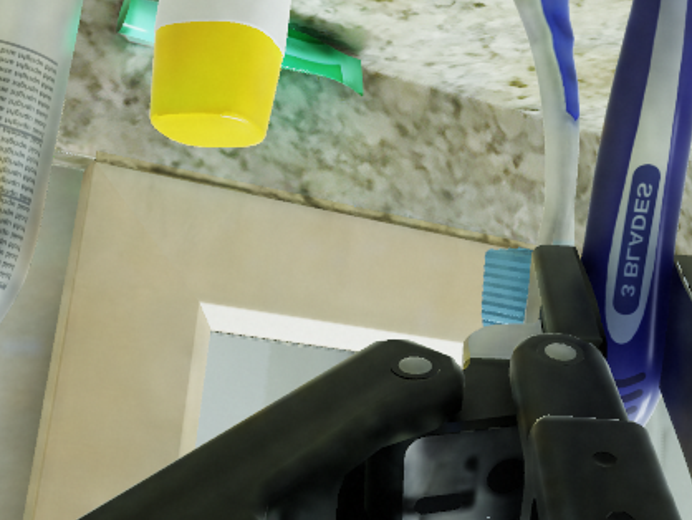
Query: How far away does the blue razor @ (629, 187) sit from the point where this was shot? In inches, please. Round it. Reply in plain English.
Result: Seen from the camera, the blue razor @ (629, 187) lies at a depth of 6 in.
Query: How far does the camera sit from the point at (80, 471)? In inches, please. Round it. Reply in plain English.
Result: The camera sees the point at (80, 471) at a depth of 16 in.
Query: How far off is the point at (146, 504) from whoever took this picture? In inches, please. Round it. Reply in plain English.
Result: The camera is separated from the point at (146, 504) by 4 in.
Query: what is distance of the point at (474, 60) to the camera
In inches, please. Round it. Reply in plain English.
Result: The point at (474, 60) is at a depth of 19 in.
Query: So how far is the blue razor @ (629, 187) from the point at (146, 504)? In inches, please. Round it. Reply in plain English.
Result: A straight line from the blue razor @ (629, 187) to the point at (146, 504) would be 3 in long.
Query: Tell me which of the point at (651, 85) and the point at (568, 144) sits nearer to the lens. Reply in plain English.
Result: In the comparison between the point at (651, 85) and the point at (568, 144), the closer to the camera is the point at (651, 85).
Query: Which of these two is further from the camera: the point at (212, 472), the point at (10, 134)? Reply in plain English.
Result: Ranking the point at (212, 472) and the point at (10, 134) by depth, the farther comes out as the point at (10, 134).
